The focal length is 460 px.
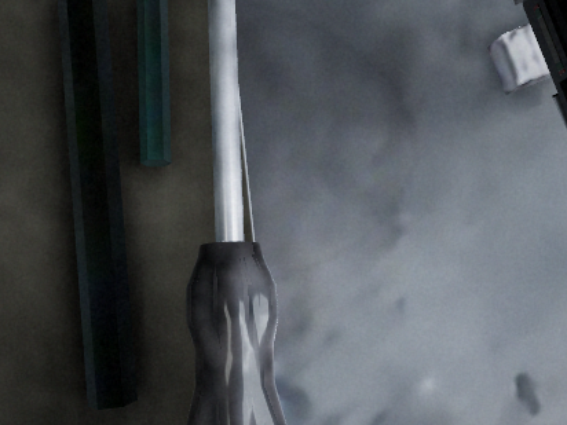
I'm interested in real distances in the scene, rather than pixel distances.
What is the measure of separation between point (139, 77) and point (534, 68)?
270mm

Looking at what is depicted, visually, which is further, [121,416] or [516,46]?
[516,46]

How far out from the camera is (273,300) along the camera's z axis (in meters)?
0.086

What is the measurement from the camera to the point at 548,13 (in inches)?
9.03

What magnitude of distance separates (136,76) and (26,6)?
33 mm

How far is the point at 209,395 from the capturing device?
80 mm

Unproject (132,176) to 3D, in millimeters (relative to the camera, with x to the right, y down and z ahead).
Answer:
(-41, -9, 121)

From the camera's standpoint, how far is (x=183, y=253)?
120mm

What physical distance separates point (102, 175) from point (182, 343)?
0.155 feet

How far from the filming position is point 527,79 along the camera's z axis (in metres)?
0.307

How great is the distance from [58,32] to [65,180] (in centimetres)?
3.9

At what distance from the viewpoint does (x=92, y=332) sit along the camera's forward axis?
0.332 feet

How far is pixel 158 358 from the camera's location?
0.114 metres

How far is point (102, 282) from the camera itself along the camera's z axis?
0.104 metres

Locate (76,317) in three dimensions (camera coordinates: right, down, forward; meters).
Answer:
(-0.054, 0.027, 0.110)
